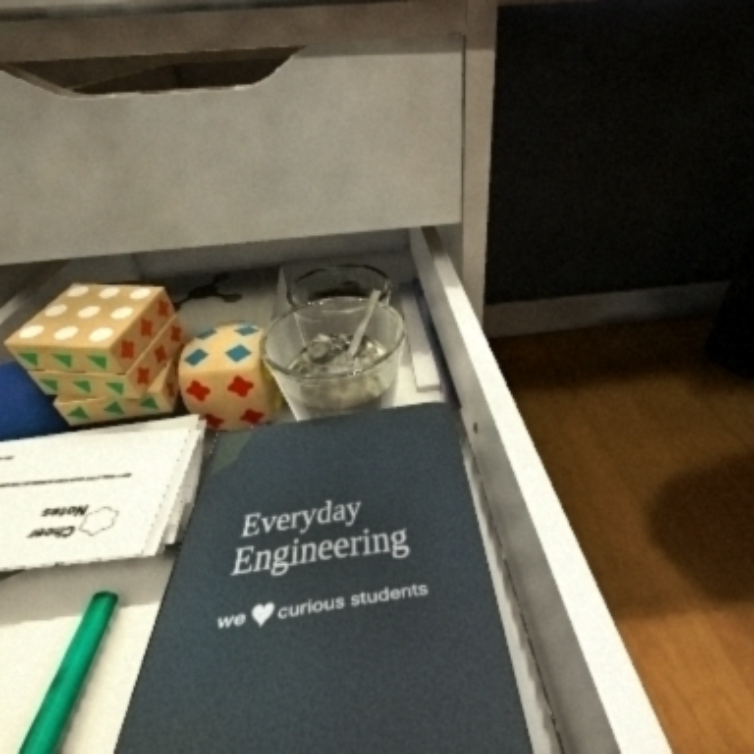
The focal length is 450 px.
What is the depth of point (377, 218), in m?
0.30
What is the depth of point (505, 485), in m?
0.20
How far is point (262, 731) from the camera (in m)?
0.15
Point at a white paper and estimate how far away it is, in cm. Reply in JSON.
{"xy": [87, 484], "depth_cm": 21.9}
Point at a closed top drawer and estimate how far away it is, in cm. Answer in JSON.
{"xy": [203, 177], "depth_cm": 26.8}
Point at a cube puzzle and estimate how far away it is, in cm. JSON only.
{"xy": [69, 338], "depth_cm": 22.8}
